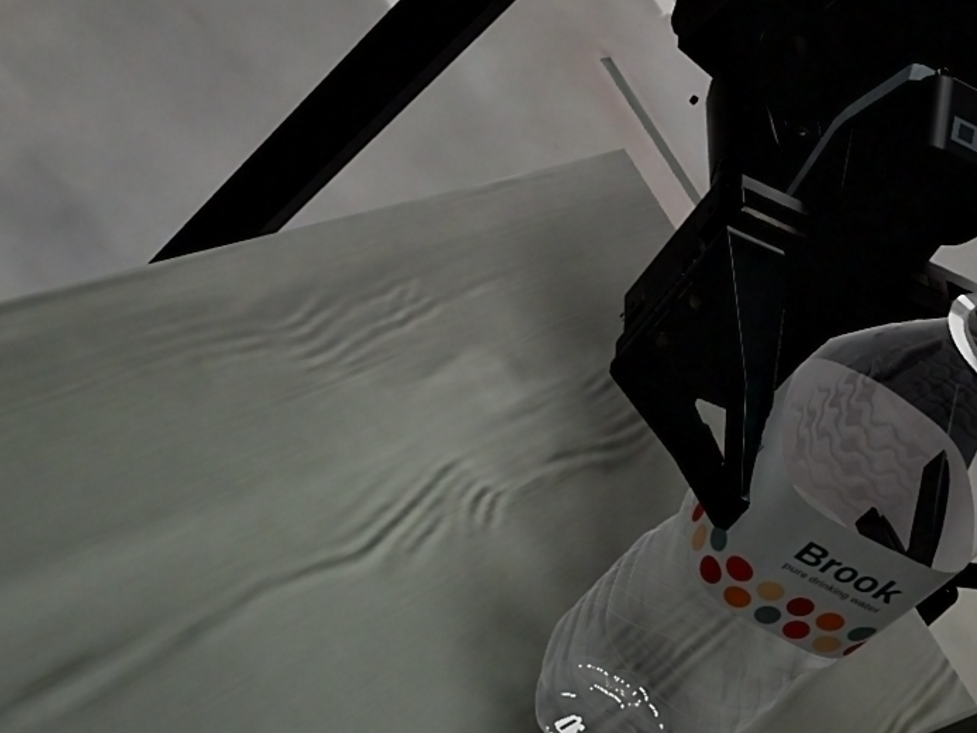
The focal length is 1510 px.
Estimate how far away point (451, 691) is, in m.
0.53
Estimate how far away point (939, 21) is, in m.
0.47
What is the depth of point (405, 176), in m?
1.90
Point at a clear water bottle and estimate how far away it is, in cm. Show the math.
Position in the image: (862, 415)
Edges: (757, 451), (913, 608)
Apparent size = sqrt((913 - 757)^2 + (608 - 451)^2) = 221 px
Actual size ≈ 6.0 cm
Distance = focal length * actual size / apparent size = 1510 * 6.0 / 221 = 41.0 cm
